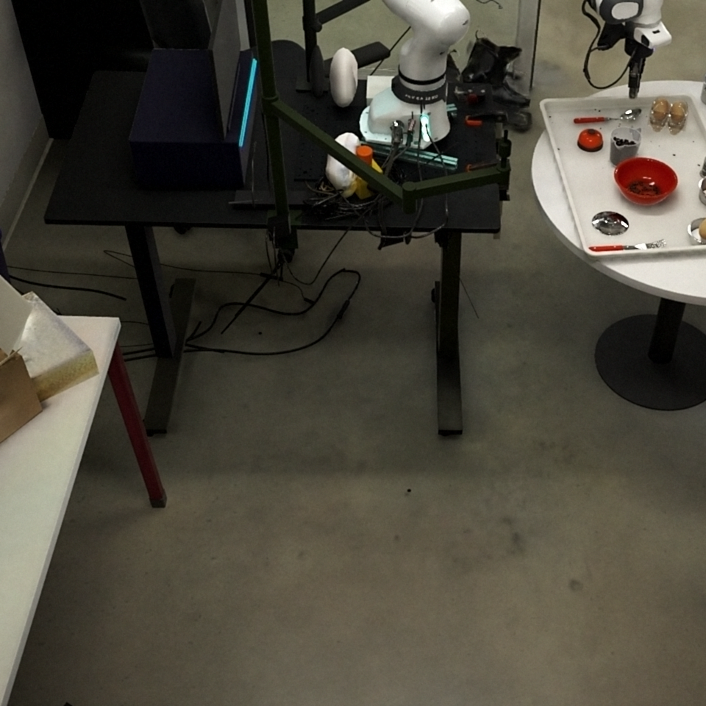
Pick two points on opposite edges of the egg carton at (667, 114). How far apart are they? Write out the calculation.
Physical size ≈ 10.6 cm
Edge pixels: (649, 111), (687, 118)
Apparent size = √((687 - 649)² + (118 - 111)²) = 39 px
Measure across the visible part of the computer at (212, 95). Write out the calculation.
Physical size ≈ 28.0 cm
Edge pixels: (142, 86), (255, 102)
Apparent size = √((255 - 142)² + (102 - 86)²) = 114 px
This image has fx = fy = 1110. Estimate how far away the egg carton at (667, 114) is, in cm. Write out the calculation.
Depth = focal length × physical size / apparent size = 1110 × 10.6 / 39 = 301.7 cm
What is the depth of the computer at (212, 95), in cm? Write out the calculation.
Depth = focal length × physical size / apparent size = 1110 × 28.0 / 114 = 272.6 cm
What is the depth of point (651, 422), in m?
3.307
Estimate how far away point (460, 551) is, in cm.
297.0
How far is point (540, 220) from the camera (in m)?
3.905
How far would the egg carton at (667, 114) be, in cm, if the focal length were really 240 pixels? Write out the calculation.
Depth = focal length × physical size / apparent size = 240 × 10.6 / 39 = 65.2 cm
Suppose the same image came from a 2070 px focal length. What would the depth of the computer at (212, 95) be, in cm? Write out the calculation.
Depth = focal length × physical size / apparent size = 2070 × 28.0 / 114 = 508.4 cm
